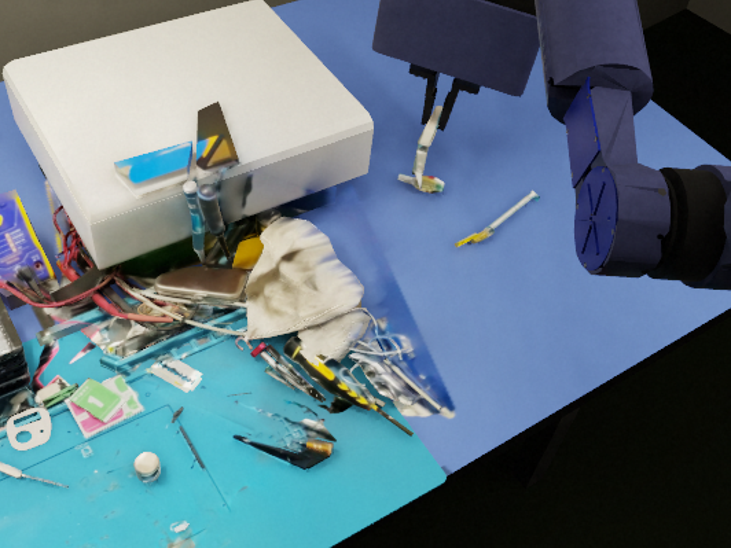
sensor-to-black yellow handled screwdriver @ <329, 377> distance: 70.2 cm
the spot at <450, 103> camera range: 83.8 cm
camera-to-spot at <323, 371> distance: 70.4 cm
depth of the white box @ <304, 117>: 77.5 cm
distance camera to the white cloth rag @ <322, 297>: 73.1 cm
